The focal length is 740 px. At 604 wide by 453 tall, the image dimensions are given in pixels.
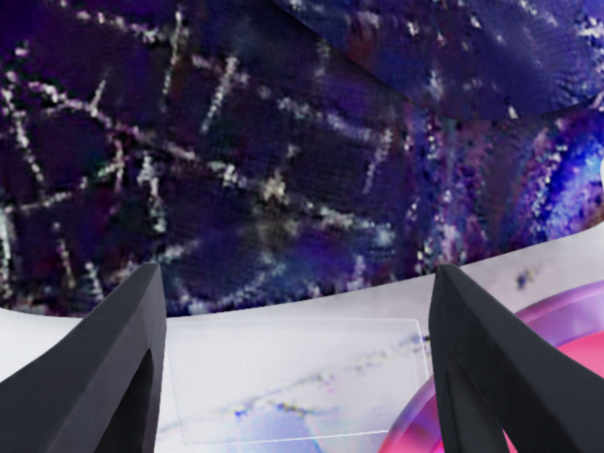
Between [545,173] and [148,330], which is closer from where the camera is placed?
[148,330]

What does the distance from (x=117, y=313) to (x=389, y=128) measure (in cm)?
14.5

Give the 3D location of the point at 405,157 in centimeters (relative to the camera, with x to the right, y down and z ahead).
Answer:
(3.2, -2.2, 23.0)

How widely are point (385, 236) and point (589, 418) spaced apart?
158 mm

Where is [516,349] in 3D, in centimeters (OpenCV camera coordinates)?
(2.7, 1.5, 9.2)

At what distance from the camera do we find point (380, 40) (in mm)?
220

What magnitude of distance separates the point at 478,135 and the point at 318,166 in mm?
50

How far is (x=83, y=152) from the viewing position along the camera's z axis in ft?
0.77

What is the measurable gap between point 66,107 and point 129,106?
2.0cm

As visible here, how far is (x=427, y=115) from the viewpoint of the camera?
22.9 centimetres

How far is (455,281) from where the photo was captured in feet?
0.38

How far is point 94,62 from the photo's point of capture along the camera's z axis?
23.0 centimetres

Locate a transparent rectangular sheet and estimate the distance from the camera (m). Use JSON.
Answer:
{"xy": [254, 377], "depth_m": 0.247}

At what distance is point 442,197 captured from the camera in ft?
0.76

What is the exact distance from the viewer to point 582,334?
0.20m

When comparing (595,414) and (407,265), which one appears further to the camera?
(407,265)

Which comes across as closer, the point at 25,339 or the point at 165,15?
the point at 165,15

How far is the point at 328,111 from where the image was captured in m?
0.23
